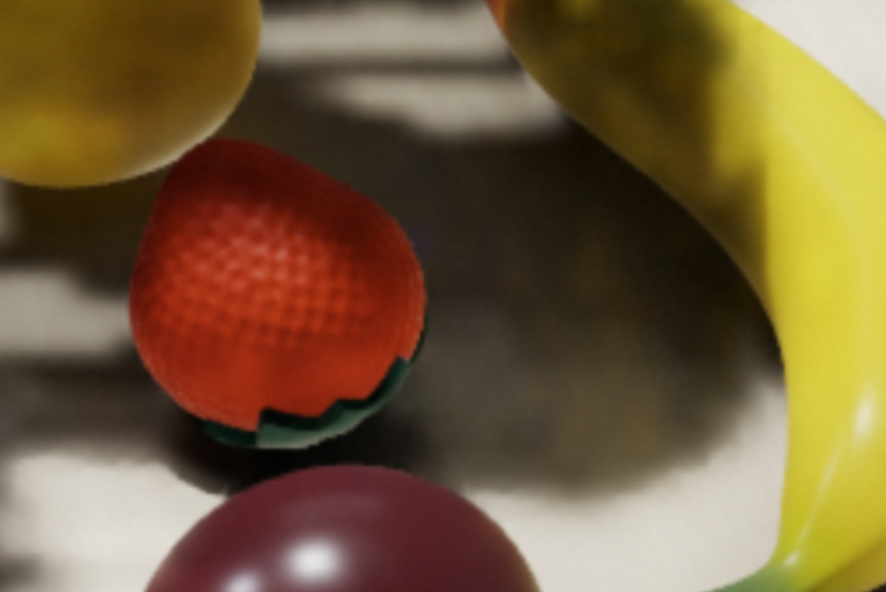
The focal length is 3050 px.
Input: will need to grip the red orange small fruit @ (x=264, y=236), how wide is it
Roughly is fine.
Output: About 5 cm, judging by the image.
